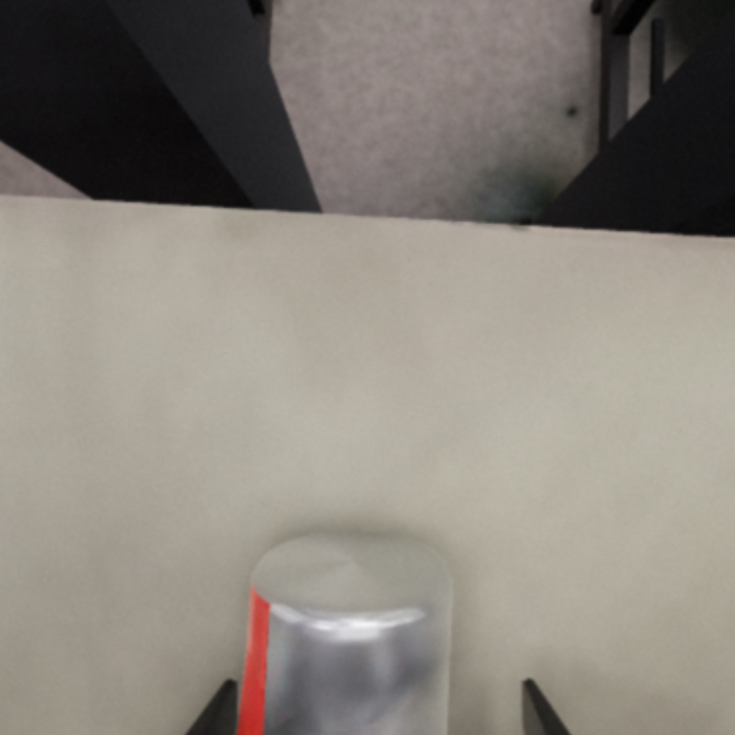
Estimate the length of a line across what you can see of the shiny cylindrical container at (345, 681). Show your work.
Actual size: about 4.6 cm
Endpoints: (243, 678), (448, 685)
Size in pixels = sqrt((448 - 243)^2 + (685 - 678)^2) = 205 px
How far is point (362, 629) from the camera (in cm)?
7.9
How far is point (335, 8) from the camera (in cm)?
93.9
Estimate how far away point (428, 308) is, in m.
0.131
